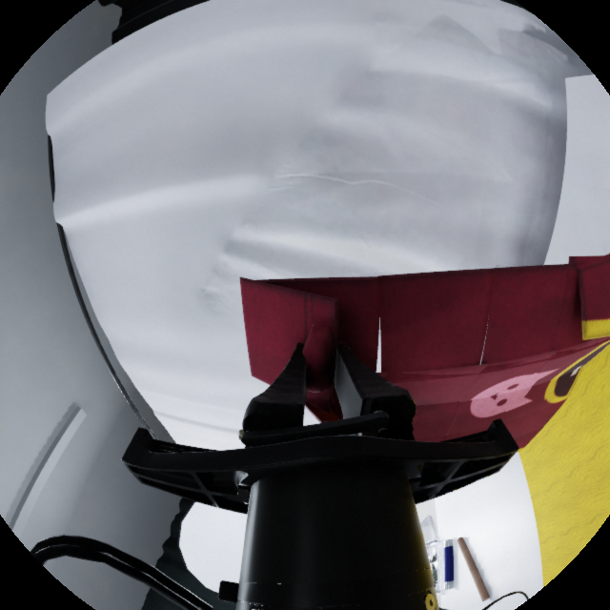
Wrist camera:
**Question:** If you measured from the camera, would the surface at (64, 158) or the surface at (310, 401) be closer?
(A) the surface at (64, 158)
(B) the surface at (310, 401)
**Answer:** B

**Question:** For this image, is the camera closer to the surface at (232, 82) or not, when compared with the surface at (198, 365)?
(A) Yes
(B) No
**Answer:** A

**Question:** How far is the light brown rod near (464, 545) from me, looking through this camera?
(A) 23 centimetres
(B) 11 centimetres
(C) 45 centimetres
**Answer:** C

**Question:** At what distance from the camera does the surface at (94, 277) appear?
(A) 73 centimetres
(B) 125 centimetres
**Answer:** A

